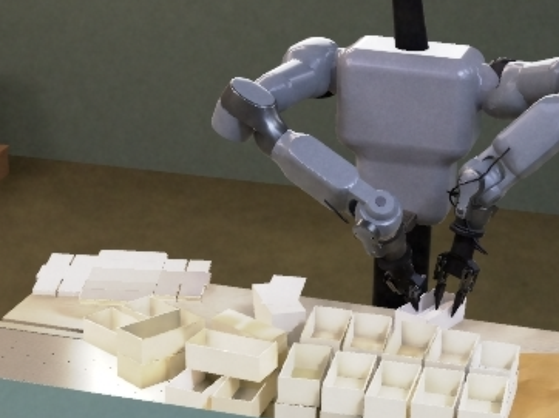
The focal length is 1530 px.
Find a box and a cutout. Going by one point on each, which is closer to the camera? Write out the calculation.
Box: at (206, 357), depth ≈ 287.9 cm
Cutout: at (124, 283), depth ≈ 336.2 cm
Compare the depths: 287.9 < 336.2
Closer to the camera: box
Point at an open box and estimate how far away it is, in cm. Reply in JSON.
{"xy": [351, 397], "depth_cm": 275.4}
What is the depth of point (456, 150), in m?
3.315
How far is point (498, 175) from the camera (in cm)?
312.4
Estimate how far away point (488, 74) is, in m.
3.286
